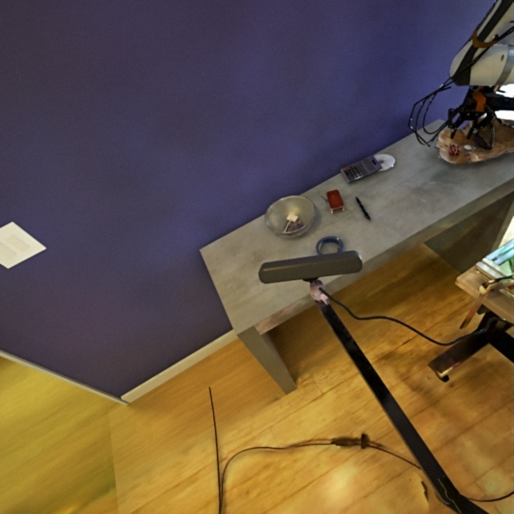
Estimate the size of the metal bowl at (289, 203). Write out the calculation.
Real size: about 19.4 cm
Edge pixels: (264, 216), (314, 216)
Apparent size = 314 - 264 = 50 px
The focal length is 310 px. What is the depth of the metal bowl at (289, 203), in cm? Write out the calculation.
Depth = focal length * real size / apparent size = 310 * 19.4 / 50 = 120.3 cm
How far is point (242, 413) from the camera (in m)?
1.568
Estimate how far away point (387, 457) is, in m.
1.293
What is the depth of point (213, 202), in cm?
117.2
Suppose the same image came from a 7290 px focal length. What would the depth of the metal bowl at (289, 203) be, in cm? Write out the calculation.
Depth = focal length * real size / apparent size = 7290 * 19.4 / 50 = 2828.5 cm
